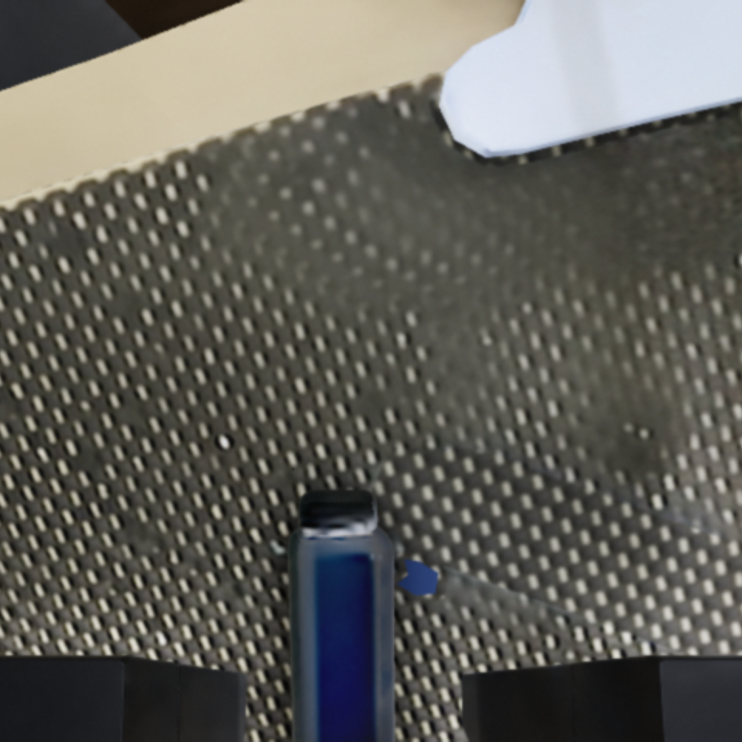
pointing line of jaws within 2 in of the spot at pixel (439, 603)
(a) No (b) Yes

b

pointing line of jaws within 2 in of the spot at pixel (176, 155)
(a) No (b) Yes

a

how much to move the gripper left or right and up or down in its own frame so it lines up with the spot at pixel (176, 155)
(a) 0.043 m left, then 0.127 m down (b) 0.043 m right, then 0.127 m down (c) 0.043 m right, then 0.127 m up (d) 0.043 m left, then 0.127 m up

d

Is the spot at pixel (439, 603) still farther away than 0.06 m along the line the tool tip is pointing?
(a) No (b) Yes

a

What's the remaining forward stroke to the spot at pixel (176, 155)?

0.009 m

